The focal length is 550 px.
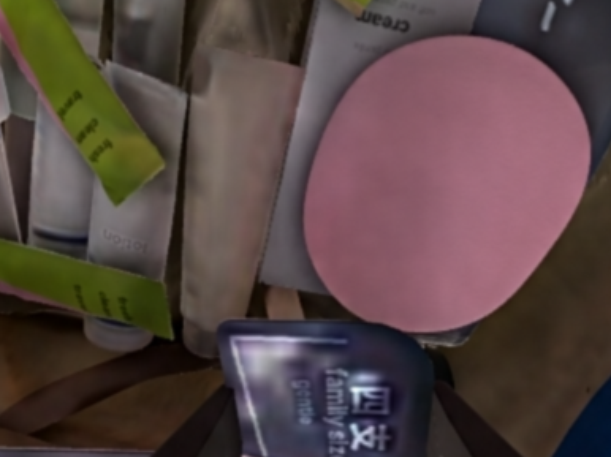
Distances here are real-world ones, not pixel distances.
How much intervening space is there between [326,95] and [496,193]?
62 millimetres

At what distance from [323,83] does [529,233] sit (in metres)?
0.08

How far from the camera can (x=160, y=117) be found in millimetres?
183

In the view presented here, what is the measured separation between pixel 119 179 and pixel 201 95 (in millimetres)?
39

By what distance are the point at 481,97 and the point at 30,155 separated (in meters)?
0.16

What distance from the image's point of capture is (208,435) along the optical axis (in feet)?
0.27

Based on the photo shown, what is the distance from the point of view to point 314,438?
10.8 cm

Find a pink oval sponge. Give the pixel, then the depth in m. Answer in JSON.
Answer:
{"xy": [466, 219], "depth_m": 0.179}

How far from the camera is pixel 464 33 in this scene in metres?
0.17

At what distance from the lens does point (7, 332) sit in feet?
0.84

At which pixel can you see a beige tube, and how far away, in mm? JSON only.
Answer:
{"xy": [230, 119], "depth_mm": 181}

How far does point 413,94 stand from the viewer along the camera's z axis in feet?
0.56

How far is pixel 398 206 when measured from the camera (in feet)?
0.60

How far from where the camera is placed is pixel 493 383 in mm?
221

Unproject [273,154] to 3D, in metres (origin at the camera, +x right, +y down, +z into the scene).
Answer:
(-0.011, -0.024, 0.187)

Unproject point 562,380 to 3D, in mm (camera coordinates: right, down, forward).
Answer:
(93, 55, 192)
